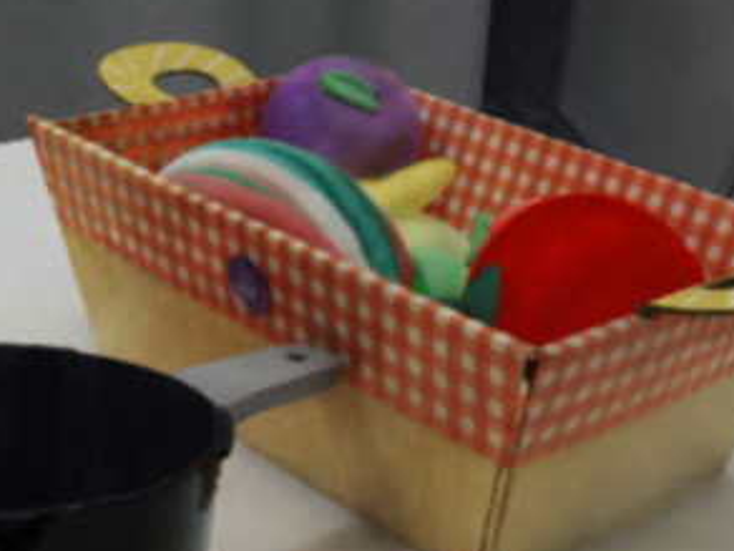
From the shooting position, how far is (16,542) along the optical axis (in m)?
0.277

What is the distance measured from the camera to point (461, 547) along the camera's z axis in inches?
16.55

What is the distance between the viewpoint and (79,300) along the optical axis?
61.3 cm

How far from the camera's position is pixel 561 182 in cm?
56.0

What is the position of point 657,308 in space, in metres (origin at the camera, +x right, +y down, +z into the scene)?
(0.084, 0.010, 0.389)

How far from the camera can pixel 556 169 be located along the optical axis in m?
0.562

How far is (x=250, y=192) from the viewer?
452 millimetres

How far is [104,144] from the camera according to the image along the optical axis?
54.3cm

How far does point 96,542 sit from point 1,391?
0.109m

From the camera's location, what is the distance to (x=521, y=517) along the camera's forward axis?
15.97 inches

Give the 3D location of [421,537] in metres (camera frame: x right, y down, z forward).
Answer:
(0.018, 0.086, 0.435)

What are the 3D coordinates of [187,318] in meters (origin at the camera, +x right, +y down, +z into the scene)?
(-0.066, 0.016, 0.491)

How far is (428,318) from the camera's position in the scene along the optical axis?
386mm

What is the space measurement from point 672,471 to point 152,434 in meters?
0.198

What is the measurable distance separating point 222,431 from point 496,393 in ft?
0.281

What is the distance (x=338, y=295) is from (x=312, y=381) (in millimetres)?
28
